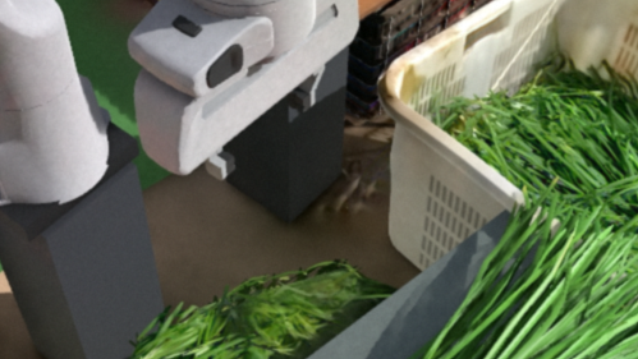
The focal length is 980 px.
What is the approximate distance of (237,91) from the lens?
0.684 m

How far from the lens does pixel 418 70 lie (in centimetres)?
139.4

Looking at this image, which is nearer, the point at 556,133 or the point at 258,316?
the point at 258,316

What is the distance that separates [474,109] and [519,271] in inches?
17.20

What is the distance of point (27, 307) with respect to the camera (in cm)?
134.4

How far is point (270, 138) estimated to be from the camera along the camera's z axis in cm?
149.5

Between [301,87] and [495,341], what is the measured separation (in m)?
0.424

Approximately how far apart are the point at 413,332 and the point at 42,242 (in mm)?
439

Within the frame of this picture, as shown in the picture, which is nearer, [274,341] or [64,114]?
[64,114]

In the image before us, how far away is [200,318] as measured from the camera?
118.3cm

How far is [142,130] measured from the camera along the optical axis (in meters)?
0.672

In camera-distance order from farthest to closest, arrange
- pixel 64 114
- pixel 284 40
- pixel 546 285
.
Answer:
pixel 546 285, pixel 64 114, pixel 284 40

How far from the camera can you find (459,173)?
131.6 cm

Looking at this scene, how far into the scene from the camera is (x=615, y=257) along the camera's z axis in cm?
113.0

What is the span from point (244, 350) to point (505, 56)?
2.247 feet

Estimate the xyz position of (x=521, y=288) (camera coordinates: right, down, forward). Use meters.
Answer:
(0.229, 0.123, 1.098)

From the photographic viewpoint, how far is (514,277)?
1.196 metres

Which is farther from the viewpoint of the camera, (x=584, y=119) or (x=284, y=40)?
(x=584, y=119)

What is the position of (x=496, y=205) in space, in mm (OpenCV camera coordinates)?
(236, 34, 1290)

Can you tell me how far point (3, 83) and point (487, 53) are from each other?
80.4cm

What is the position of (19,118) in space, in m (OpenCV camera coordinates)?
(-0.307, -0.063, 1.013)

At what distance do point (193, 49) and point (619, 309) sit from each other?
0.672m

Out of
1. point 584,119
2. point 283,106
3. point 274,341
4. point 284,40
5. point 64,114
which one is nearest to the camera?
point 284,40
